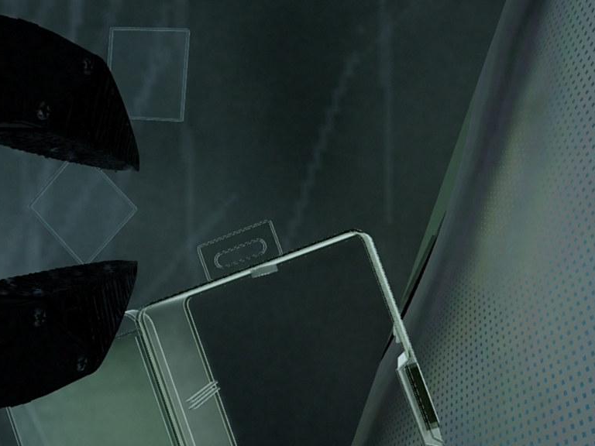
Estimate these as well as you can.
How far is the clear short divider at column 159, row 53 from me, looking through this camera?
Approximately 11.6 inches.
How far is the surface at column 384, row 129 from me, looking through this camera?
Approximately 10.6 inches.
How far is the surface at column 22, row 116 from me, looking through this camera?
Approximately 4.8 inches.
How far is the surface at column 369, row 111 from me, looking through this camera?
Approximately 10.6 inches.
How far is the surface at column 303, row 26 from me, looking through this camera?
Approximately 10.9 inches.
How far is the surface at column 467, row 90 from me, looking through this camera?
Approximately 10.2 inches.
